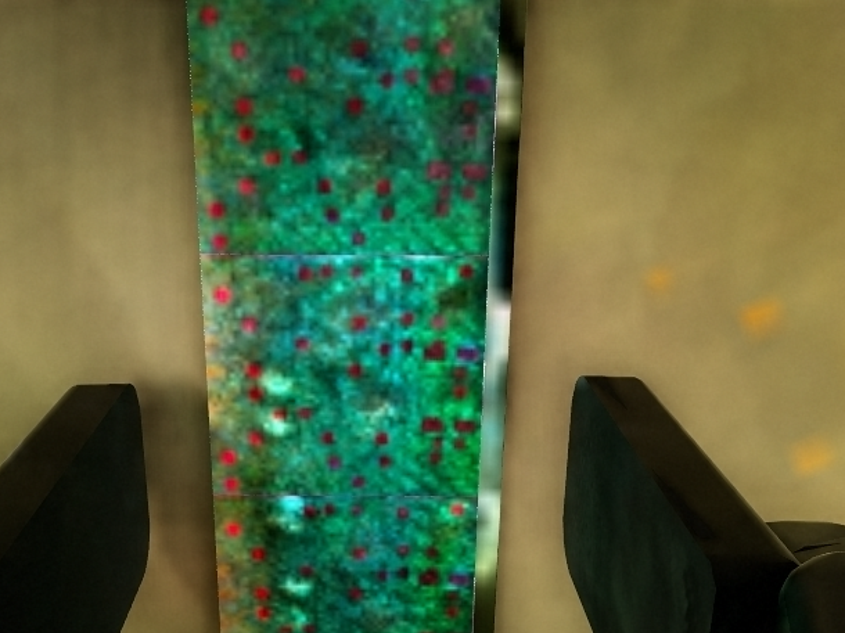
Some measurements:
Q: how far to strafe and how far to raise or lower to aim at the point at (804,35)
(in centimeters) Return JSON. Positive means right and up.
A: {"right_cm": 4.6, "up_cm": 4.4}
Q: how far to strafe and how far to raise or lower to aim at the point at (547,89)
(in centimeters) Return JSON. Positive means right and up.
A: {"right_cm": 2.0, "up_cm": 3.8}
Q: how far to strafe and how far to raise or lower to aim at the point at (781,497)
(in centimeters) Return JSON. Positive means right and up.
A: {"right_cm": 5.1, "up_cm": -0.9}
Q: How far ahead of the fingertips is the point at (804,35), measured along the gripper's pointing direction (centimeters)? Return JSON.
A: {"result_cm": 0.7}
